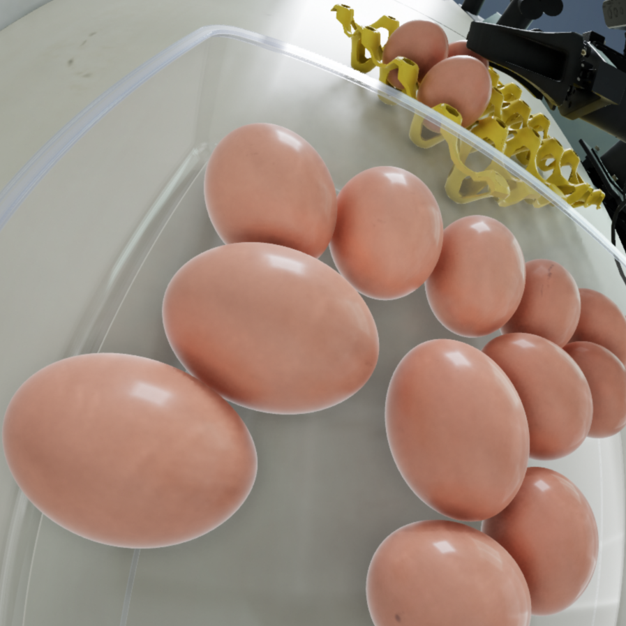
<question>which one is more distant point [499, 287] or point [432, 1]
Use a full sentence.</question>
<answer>Ranking point [499, 287] and point [432, 1] by depth, the farther comes out as point [432, 1].</answer>
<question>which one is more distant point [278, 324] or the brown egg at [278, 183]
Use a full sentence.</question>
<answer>Ranking point [278, 324] and the brown egg at [278, 183] by depth, the farther comes out as the brown egg at [278, 183].</answer>
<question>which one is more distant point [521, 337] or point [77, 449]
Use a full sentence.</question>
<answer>Ranking point [521, 337] and point [77, 449] by depth, the farther comes out as point [521, 337].</answer>
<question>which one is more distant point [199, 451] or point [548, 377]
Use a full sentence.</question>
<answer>Ranking point [199, 451] and point [548, 377] by depth, the farther comes out as point [548, 377].</answer>
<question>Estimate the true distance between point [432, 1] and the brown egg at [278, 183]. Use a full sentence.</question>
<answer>A straight line from point [432, 1] to the brown egg at [278, 183] would be 1.061 m long.</answer>
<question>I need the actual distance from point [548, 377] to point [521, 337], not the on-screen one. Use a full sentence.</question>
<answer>A straight line from point [548, 377] to point [521, 337] would be 0.019 m long.</answer>
